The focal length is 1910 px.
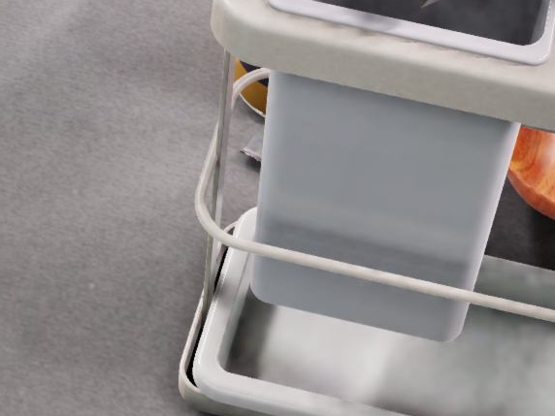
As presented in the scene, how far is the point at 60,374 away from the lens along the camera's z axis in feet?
1.781

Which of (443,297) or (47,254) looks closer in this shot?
(443,297)

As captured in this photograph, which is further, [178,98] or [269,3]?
[178,98]

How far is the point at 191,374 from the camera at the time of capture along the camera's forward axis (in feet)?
1.793

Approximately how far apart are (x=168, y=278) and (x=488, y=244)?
0.099 m

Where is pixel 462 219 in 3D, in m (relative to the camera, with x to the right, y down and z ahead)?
(0.045, 0.003, 0.464)

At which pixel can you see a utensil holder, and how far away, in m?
[444, 78], 0.413 m

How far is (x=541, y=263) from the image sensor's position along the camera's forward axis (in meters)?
0.580

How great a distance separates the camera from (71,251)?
56.9cm

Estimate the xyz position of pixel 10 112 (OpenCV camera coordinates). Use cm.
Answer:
(-8.4, -3.0, 60.0)

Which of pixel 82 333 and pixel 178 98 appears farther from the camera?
pixel 178 98

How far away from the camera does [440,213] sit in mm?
465

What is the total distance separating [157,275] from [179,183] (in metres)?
0.035

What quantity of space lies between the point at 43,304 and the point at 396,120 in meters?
0.158

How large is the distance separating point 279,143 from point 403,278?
0.048m

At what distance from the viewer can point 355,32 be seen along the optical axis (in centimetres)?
41.5

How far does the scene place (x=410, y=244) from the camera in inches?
18.78

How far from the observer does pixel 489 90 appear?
1.356 ft
